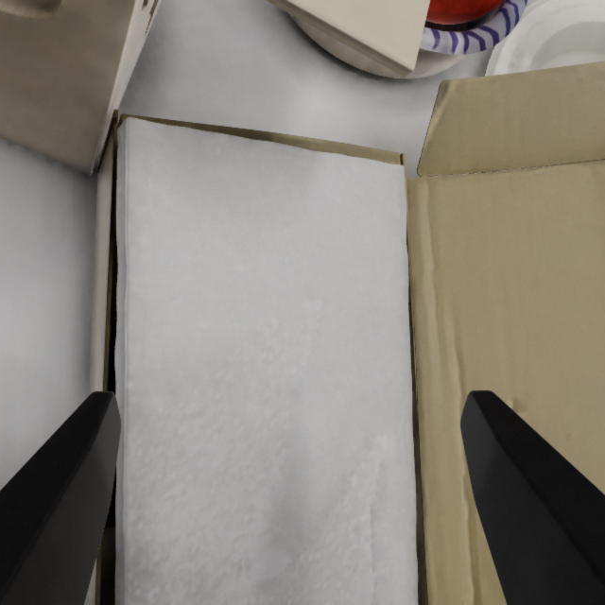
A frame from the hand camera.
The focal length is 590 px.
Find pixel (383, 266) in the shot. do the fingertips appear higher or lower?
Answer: In the shot, the fingertips appear lower than pixel (383, 266).
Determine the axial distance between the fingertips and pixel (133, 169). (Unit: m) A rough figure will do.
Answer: 0.09 meters.
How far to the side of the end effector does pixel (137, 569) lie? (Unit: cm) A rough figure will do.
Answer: 4 centimeters left.
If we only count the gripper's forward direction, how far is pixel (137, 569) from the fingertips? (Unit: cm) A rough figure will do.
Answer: 1 centimeter.
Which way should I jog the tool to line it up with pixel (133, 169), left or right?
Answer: Left.
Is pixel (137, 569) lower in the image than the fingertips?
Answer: Yes.
